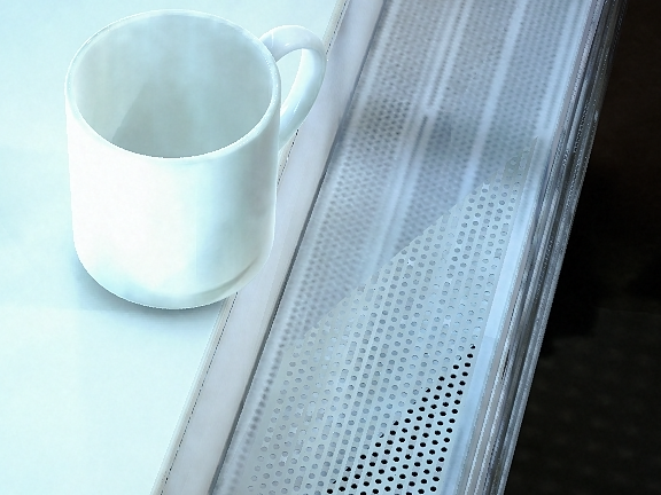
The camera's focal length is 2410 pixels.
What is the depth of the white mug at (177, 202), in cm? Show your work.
True size: about 13.0 cm
Endpoints: (162, 308), (204, 12)
Size in pixels = sqrt((204 - 162)^2 + (308 - 12)^2) = 299 px
Distance from the camera = focal length * true size / size in pixels = 2410 * 13.0 / 299 = 104.8 cm
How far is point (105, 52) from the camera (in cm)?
104.0
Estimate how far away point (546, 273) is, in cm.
164.8
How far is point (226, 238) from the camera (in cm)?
103.0
